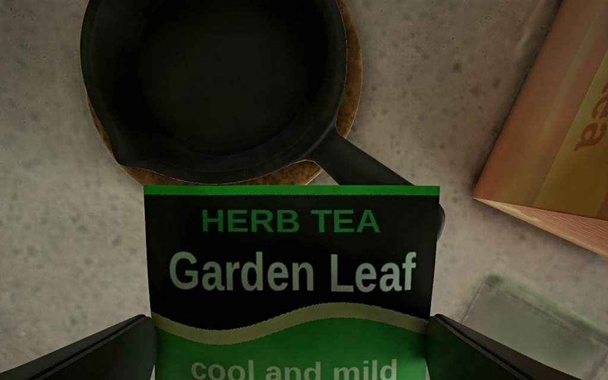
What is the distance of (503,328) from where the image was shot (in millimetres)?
212

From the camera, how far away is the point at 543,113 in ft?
0.562

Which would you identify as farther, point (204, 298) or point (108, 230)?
point (108, 230)

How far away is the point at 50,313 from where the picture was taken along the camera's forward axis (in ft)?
0.721

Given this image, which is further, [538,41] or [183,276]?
[538,41]

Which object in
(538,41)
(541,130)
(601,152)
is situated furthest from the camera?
(538,41)

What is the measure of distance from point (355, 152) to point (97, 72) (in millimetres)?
98

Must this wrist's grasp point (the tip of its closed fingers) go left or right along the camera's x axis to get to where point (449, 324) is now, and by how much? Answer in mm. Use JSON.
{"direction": "right", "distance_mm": 33}

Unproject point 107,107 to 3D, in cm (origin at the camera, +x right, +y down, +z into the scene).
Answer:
(-7.1, -3.0, 16.2)

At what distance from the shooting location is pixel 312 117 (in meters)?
0.162

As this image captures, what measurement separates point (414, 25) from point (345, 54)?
7.0 cm

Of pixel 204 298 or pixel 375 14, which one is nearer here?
pixel 204 298

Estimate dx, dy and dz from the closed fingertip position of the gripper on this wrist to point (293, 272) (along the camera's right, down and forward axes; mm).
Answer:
(1, -14, -3)

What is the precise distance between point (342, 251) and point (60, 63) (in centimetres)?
18.5

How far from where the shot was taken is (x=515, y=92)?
0.207m

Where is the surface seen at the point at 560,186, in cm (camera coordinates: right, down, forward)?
(7.8, -0.1, 13.7)

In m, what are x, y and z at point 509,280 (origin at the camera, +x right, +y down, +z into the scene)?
(0.097, 0.043, 0.211)

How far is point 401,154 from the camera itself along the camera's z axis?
0.211 metres

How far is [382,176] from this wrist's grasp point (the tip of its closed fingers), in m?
0.073

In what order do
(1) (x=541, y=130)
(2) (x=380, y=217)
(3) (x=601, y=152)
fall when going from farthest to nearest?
(1) (x=541, y=130)
(3) (x=601, y=152)
(2) (x=380, y=217)

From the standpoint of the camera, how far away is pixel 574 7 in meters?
0.187

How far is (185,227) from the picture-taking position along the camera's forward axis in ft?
0.333

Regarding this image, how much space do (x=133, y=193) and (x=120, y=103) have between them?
0.060 m

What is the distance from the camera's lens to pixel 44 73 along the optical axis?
21.5 cm

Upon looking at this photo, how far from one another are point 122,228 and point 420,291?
16.2cm

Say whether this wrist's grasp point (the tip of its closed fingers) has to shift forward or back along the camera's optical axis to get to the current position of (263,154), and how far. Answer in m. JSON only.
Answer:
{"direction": "forward", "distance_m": 0.061}
